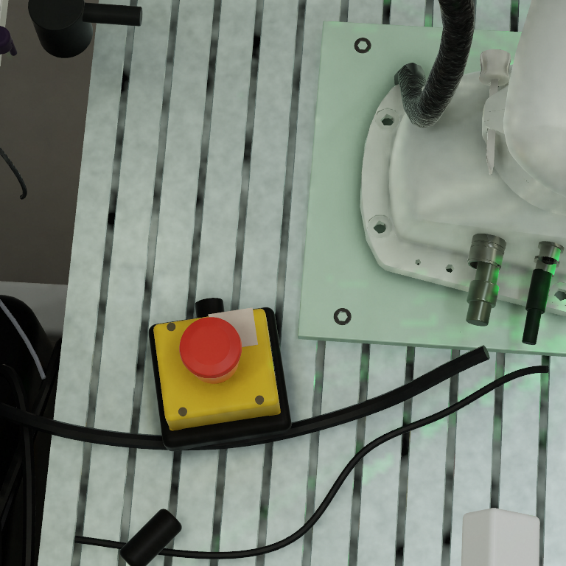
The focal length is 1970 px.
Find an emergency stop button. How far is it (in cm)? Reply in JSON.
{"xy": [226, 390], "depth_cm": 130.1}
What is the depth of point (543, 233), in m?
1.282
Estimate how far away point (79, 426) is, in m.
1.345
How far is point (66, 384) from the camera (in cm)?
136.2
